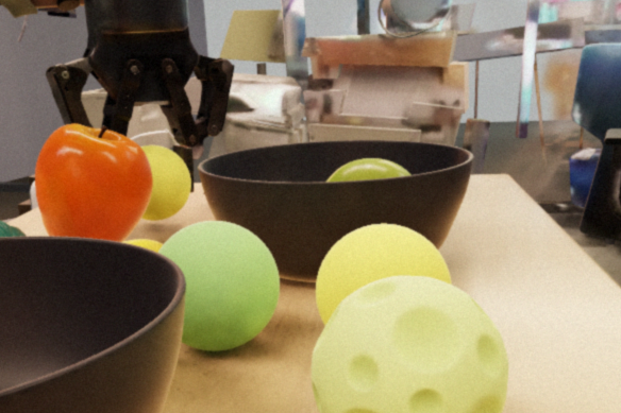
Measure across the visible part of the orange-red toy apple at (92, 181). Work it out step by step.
Actual size: about 7.4 cm
Endpoints: (35, 177), (152, 187)
Size in pixels = sqrt((152 - 35)^2 + (187 - 177)^2) = 117 px
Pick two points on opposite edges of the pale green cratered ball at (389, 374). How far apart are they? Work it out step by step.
Actual size: about 6.1 cm
Endpoints: (311, 374), (508, 374)
Size in pixels = 508 - 311 = 197 px
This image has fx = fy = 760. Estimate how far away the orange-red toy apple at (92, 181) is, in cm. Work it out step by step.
Distance from the camera = focal length * actual size / size in pixels = 760 * 7.4 / 117 = 48.1 cm
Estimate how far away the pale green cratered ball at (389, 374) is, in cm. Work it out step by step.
Distance from the camera = focal length * actual size / size in pixels = 760 * 6.1 / 197 = 23.5 cm
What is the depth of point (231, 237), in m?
0.335
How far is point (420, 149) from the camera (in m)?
0.527
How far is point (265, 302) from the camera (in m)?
0.338
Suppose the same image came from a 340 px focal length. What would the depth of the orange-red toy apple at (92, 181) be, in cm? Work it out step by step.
Distance from the camera = focal length * actual size / size in pixels = 340 * 7.4 / 117 = 21.5 cm
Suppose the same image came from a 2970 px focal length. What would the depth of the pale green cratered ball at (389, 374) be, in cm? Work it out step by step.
Distance from the camera = focal length * actual size / size in pixels = 2970 * 6.1 / 197 = 92.0 cm
